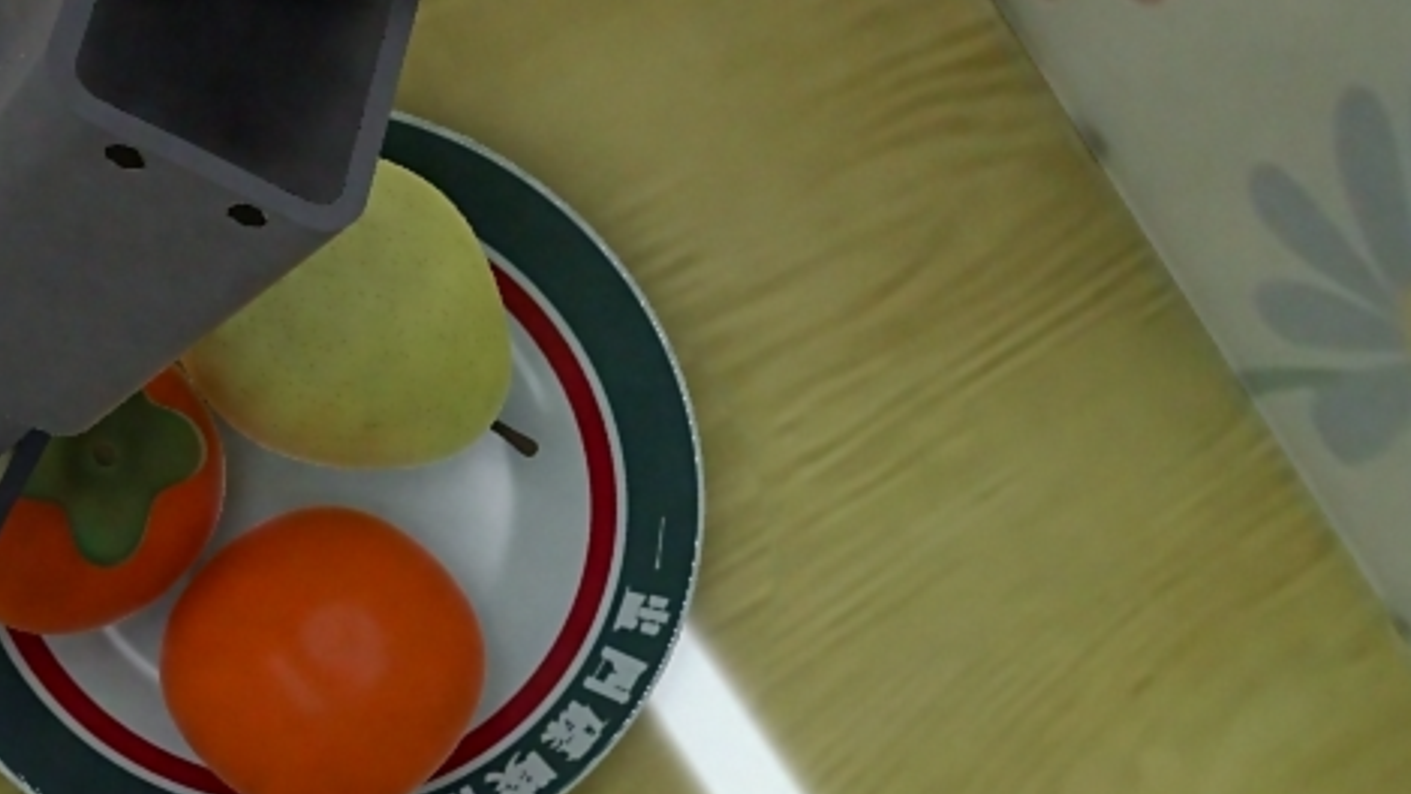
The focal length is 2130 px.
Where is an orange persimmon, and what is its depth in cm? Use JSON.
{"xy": [362, 651], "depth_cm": 47.7}
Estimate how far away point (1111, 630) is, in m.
0.601
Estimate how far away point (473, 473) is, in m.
0.551
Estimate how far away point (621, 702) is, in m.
0.532
